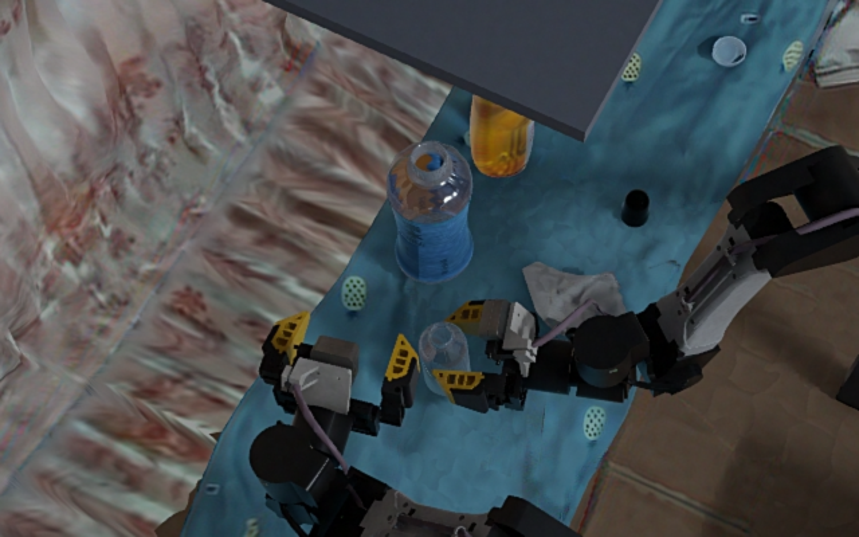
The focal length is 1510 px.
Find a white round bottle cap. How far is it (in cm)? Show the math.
Pixel: (720, 54)
Edge pixels: (713, 52), (745, 52)
Size in pixels = 745 − 713 = 32 px
True size ≈ 4.0 cm
Depth = focal length × true size ÷ size in pixels = 1510 × 4.0 ÷ 32 = 188.8 cm
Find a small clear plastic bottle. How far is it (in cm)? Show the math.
Pixel: (432, 351)
Edge pixels: (421, 362), (468, 354)
Size in pixels = √((468 − 421)² + (362 − 354)²) = 48 px
True size ≈ 5.0 cm
Depth = focal length × true size ÷ size in pixels = 1510 × 5.0 ÷ 48 = 157.3 cm
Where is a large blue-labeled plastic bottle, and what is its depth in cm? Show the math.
Pixel: (430, 204)
Edge pixels: (394, 213), (468, 212)
Size in pixels = √((468 − 394)² + (213 − 212)²) = 74 px
True size ≈ 7.9 cm
Depth = focal length × true size ÷ size in pixels = 1510 × 7.9 ÷ 74 = 161.2 cm
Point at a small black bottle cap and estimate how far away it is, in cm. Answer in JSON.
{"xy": [631, 216], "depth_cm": 173.0}
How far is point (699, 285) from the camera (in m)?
1.452
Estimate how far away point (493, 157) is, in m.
1.726
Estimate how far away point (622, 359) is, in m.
1.470
